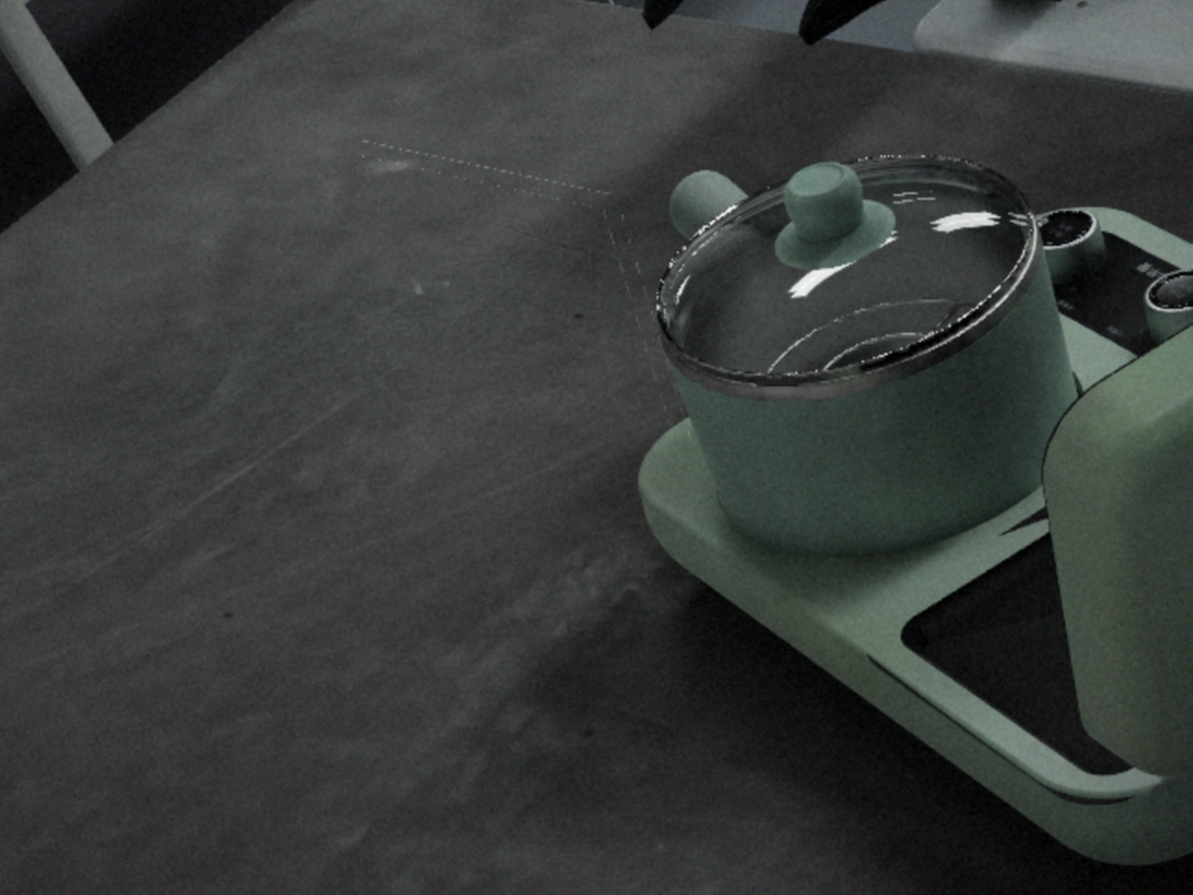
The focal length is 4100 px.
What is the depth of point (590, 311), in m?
1.96
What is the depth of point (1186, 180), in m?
1.90
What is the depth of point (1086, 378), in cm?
168.9
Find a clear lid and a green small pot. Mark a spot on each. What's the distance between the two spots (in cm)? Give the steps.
Clear lid: at (829, 230), depth ≈ 162.1 cm
Green small pot: at (929, 424), depth ≈ 159.8 cm
Offset across the image ≈ 8.5 cm
Depth offset = 162.1 - 159.8 = 2.3 cm
Distance = sqrt(offset across the image^2 + depth offset^2) = sqrt(8.5^2 + 2.3^2) = 8.8 cm
